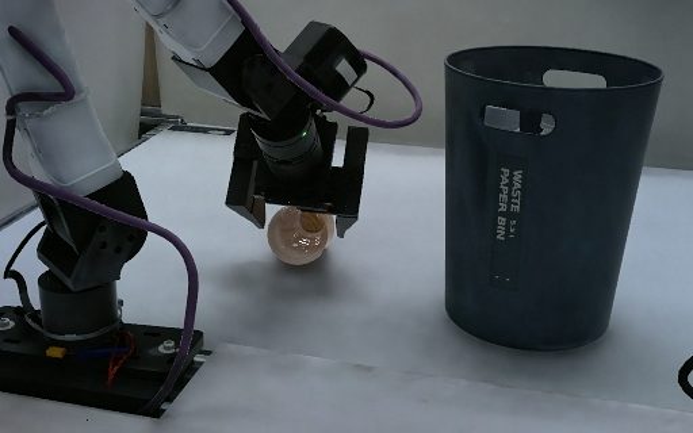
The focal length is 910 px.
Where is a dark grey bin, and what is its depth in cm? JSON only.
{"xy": [501, 259], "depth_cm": 79.3}
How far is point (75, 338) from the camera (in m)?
0.733
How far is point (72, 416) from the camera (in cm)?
69.6
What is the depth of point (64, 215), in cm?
69.1
